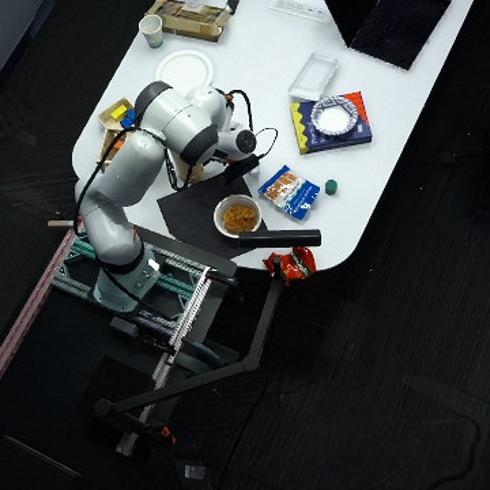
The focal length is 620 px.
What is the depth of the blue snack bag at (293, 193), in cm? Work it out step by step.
True span ≈ 17.3 cm
Edges: (269, 178), (311, 205)
Apparent span = √((311 − 269)² + (205 − 178)²) = 50 px
Distance = focal length × true span / apparent span = 620 × 17.3 / 50 = 214.5 cm
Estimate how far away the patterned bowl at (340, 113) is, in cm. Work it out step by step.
True span ≈ 15.5 cm
Edges: (310, 115), (357, 115)
Apparent span = 357 − 310 = 47 px
Distance = focal length × true span / apparent span = 620 × 15.5 / 47 = 204.5 cm
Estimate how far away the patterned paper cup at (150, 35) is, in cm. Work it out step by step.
True span ≈ 12.1 cm
Edges: (149, 15), (152, 48)
Apparent span = √((152 − 149)² + (48 − 15)²) = 33 px
Distance = focal length × true span / apparent span = 620 × 12.1 / 33 = 227.3 cm
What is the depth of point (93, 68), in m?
3.357
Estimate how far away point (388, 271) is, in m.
2.657
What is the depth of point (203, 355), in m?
2.645
